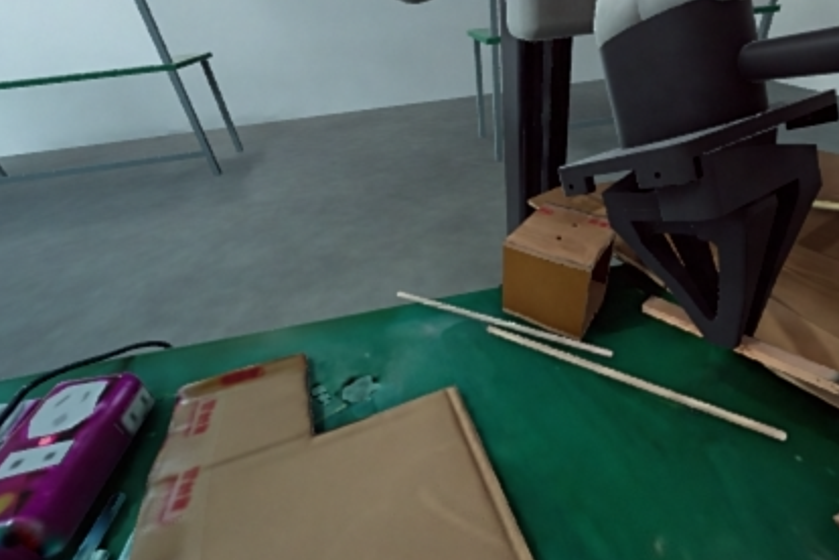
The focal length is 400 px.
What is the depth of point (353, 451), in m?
0.243
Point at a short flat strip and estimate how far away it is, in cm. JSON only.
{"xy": [787, 358], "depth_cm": 16.9}
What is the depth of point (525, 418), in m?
0.263
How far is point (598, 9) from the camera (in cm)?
17.4
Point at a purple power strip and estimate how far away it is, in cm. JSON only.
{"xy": [1, 506], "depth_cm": 20.6}
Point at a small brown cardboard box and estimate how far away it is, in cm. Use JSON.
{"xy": [546, 276], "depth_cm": 30.3}
